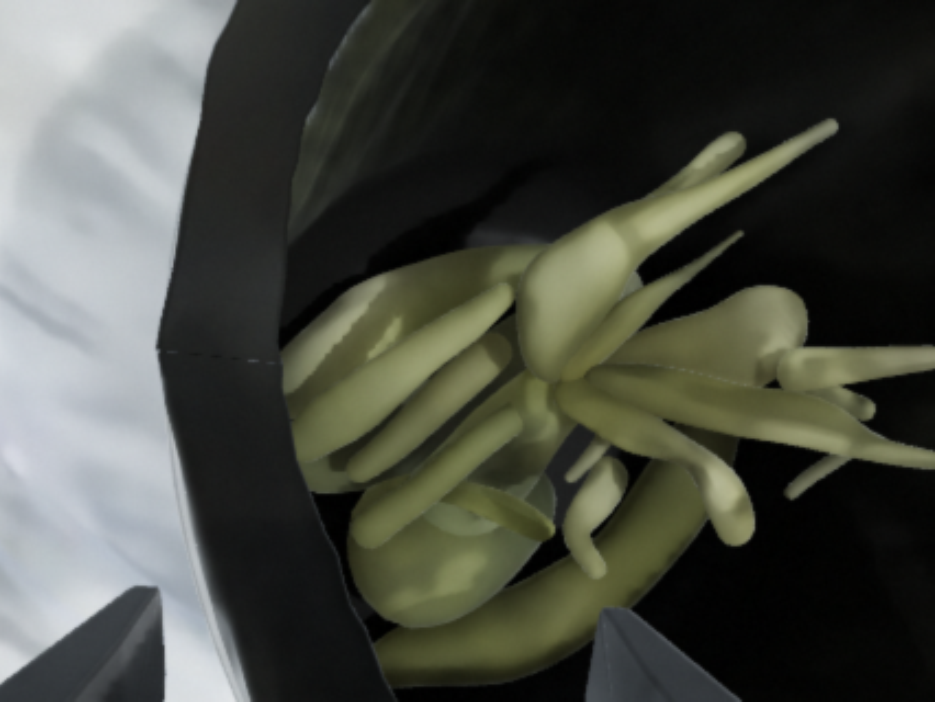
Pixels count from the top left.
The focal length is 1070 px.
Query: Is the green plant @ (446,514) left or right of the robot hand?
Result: I'm going with right.
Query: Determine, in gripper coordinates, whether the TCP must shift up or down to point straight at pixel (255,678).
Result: Go down.
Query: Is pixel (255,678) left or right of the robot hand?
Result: I'm going with left.
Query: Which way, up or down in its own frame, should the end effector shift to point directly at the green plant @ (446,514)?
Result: It's down in the gripper's frame.
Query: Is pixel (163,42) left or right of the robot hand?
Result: I'm going with left.
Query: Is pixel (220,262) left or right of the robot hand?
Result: I'm going with left.
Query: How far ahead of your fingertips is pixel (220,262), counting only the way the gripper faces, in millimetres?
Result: 59 millimetres from the fingertips.
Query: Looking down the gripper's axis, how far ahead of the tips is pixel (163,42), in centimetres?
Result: 33.7 centimetres from the fingertips.
